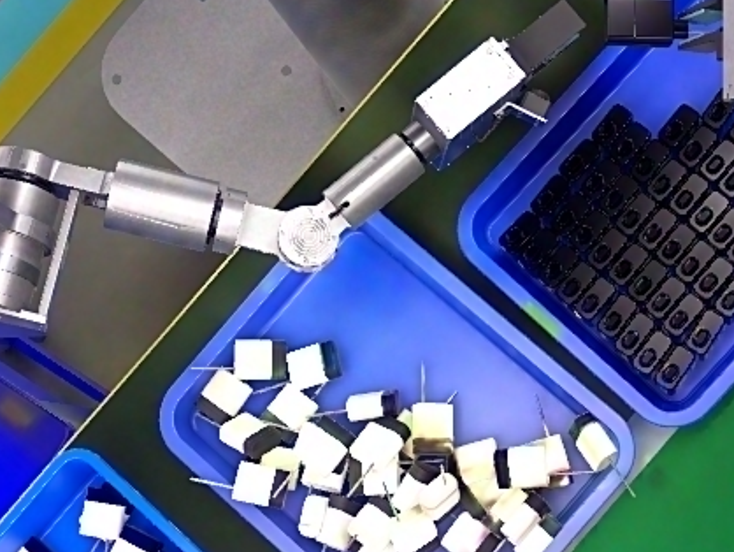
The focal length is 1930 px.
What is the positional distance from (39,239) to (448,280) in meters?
0.450

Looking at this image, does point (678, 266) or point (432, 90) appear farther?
point (678, 266)

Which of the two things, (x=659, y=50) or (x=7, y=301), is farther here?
(x=659, y=50)

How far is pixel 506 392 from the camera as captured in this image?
189.3 cm

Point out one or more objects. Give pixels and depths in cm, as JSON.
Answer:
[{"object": "black rectangular case", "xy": [654, 11], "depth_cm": 163.1}]

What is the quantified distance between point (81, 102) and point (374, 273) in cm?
103.1

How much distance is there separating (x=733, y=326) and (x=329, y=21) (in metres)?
0.489

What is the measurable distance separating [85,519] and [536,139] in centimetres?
58.3

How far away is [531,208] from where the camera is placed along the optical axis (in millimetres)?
1859

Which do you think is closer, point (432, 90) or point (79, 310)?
point (432, 90)

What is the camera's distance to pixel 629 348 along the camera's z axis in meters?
1.822

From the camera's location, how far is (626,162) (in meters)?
1.849

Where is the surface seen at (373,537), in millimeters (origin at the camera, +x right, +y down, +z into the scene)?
(6, 251, 1850)

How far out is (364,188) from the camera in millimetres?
1609

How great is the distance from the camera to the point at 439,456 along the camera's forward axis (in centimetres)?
189.5

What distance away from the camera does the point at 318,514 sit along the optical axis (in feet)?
6.100

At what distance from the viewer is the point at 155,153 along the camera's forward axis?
2805mm

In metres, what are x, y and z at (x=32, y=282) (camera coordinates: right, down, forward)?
(-0.279, 0.005, 1.609)
